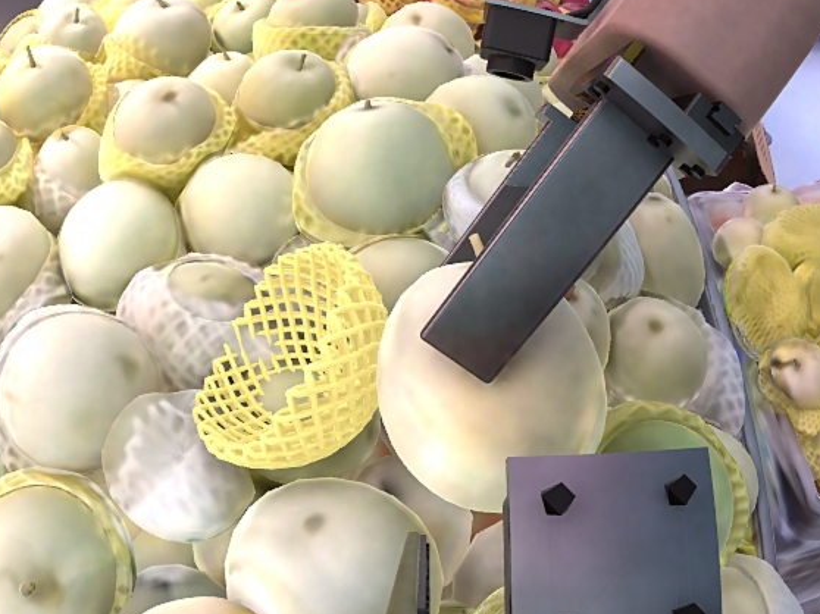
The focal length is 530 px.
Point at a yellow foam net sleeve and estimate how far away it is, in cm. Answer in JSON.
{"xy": [282, 441], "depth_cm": 19.8}
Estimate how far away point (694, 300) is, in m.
0.385
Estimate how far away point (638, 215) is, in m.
0.380
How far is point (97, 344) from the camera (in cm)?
23.0
